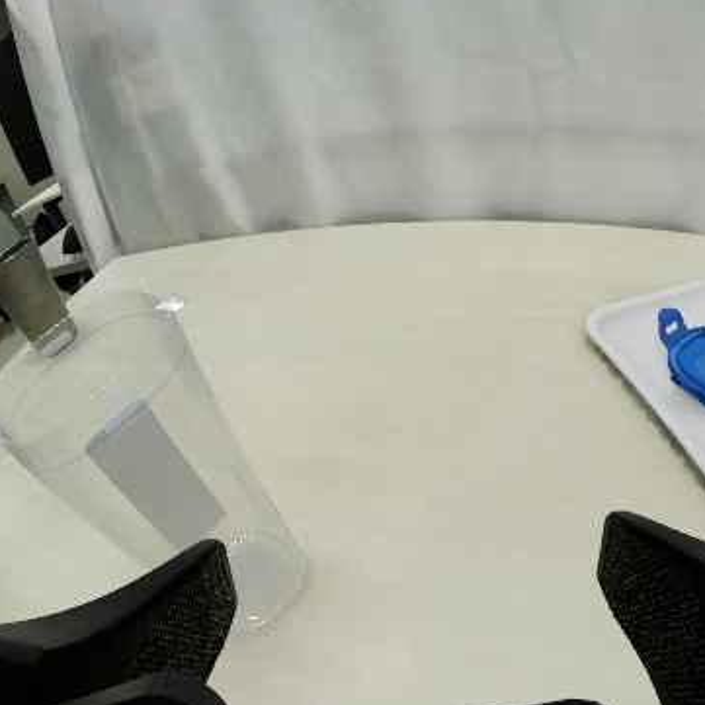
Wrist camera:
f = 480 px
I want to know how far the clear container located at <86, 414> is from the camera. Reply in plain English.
The clear container located at <86, 414> sits about 0.118 metres away.
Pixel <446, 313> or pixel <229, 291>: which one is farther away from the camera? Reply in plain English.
Pixel <229, 291> is further.
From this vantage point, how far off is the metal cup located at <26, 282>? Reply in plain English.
The metal cup located at <26, 282> sits about 0.474 metres away.
